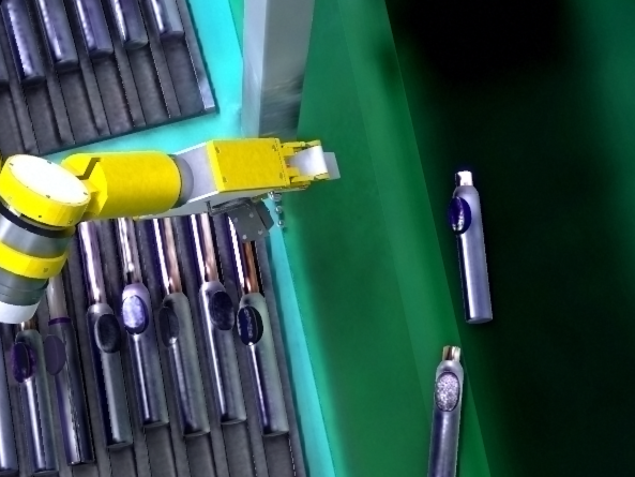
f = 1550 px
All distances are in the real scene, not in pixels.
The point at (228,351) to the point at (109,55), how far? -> roughly 0.33 m
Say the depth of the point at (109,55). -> roughly 1.56 m
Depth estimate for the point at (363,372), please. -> roughly 1.50 m
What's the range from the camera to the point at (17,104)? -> roughly 1.53 m
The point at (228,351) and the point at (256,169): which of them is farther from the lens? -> the point at (228,351)
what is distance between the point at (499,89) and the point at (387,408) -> roughly 0.35 m
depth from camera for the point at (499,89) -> roughly 1.58 m
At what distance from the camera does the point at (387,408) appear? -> roughly 1.50 m
